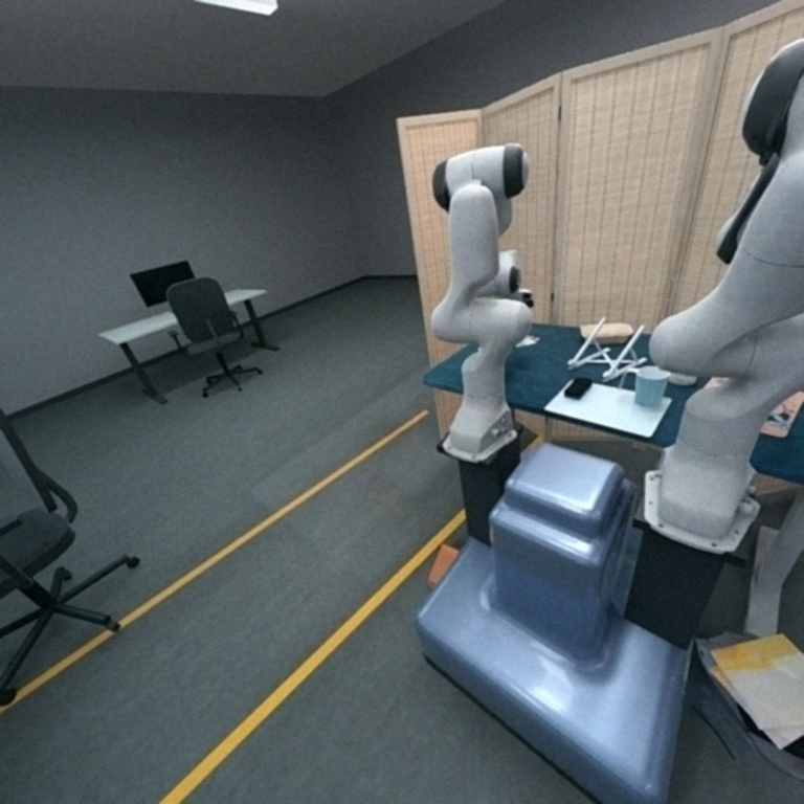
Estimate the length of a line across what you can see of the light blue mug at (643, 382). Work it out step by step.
Physical size ≈ 11.4 cm
Opposite edges: (637, 404), (648, 366)
Apparent size = √((648 − 637)² + (404 − 366)²) = 40 px
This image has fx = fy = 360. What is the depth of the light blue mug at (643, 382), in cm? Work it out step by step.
Distance = focal length × physical size ÷ apparent size = 360 × 11.4 ÷ 40 = 102.6 cm
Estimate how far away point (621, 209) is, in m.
1.46
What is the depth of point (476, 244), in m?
0.77
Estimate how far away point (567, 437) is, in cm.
204.7
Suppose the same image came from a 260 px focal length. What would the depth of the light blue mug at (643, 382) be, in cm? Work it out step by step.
Distance = focal length × physical size ÷ apparent size = 260 × 11.4 ÷ 40 = 74.1 cm
